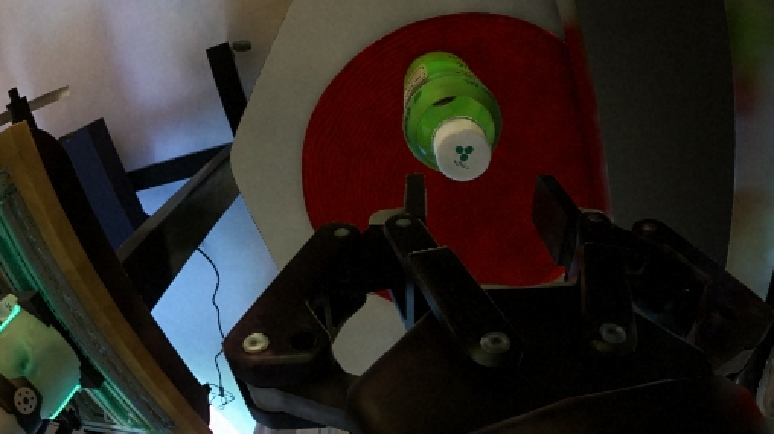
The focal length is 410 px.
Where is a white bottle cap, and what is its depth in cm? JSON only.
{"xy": [466, 149], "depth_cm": 21.4}
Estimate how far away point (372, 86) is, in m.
0.407
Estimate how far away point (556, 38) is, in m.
0.382
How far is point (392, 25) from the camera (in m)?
0.384
